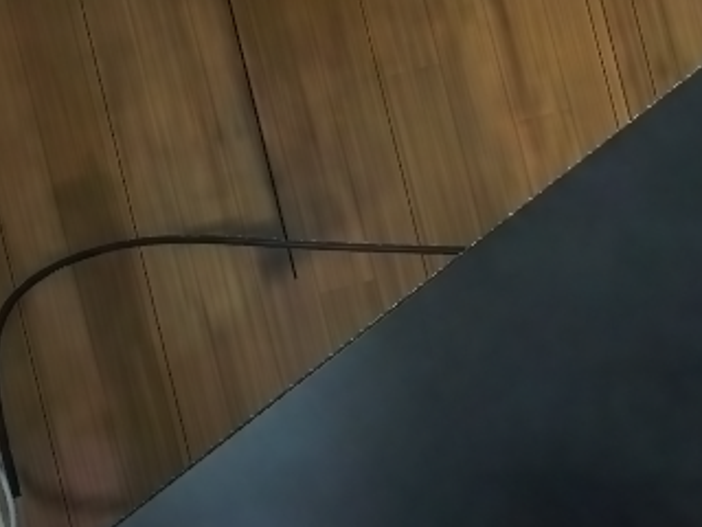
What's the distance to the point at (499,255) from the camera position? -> 8.2 centimeters.
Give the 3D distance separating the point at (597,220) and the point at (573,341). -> 1.9 centimeters.
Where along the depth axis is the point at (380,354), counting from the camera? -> 8.2 centimeters.
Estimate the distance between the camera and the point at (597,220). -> 8.0 centimeters.
